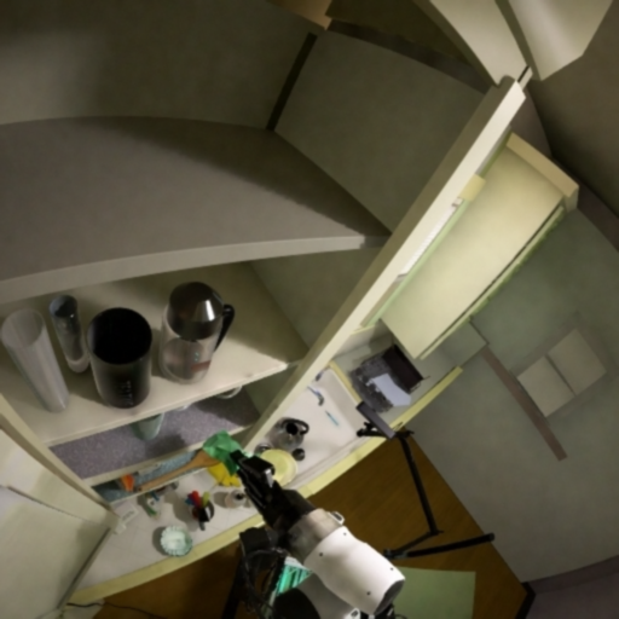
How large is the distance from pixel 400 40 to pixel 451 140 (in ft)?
0.56

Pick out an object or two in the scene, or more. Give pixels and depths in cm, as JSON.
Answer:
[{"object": "tall glass", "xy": [21, 330], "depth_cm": 22.2}, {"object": "green packet", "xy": [221, 445], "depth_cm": 51.8}, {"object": "coffee press", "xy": [204, 306], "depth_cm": 32.4}, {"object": "wooden utensil", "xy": [201, 457], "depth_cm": 85.1}]

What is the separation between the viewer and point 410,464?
3.732 ft

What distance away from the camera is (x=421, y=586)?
1.08 m

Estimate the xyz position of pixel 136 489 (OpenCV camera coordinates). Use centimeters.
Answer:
(-49.5, 51.2, 70.4)

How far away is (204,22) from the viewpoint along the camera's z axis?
0.28 m

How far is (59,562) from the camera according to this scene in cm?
31.3

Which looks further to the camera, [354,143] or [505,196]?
[505,196]

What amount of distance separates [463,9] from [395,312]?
5.313 feet

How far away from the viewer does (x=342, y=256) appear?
0.45 meters

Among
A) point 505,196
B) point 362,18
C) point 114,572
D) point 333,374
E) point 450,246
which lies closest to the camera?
point 362,18

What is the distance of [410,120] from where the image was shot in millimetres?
320

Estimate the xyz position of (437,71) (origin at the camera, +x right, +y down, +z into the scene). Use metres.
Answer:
(0.149, -0.278, 0.274)

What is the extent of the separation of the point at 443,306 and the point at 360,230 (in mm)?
1277

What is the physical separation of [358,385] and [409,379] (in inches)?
13.12

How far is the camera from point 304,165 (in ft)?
1.38

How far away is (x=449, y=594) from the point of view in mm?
1075

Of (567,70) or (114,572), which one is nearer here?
(567,70)
